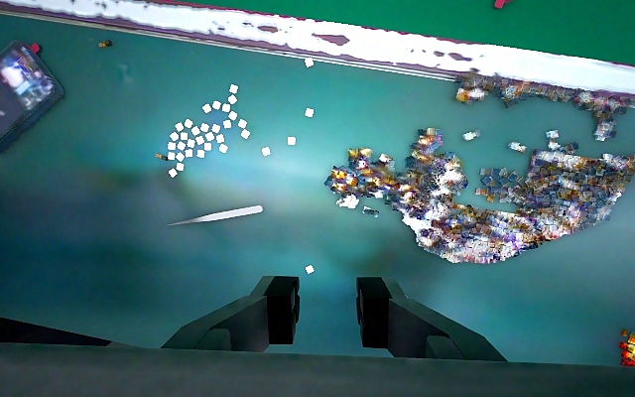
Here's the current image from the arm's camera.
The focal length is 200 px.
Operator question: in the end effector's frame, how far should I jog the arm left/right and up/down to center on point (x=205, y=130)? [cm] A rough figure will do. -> left: 17 cm, up: 11 cm
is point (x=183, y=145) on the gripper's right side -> no
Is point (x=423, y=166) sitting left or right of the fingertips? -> right
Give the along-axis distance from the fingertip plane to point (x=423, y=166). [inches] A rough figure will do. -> 7 in
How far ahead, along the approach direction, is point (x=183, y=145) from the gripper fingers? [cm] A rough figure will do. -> 19 cm
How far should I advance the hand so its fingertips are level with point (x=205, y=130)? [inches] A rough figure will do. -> 7 in
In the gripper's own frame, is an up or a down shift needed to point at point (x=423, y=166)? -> up
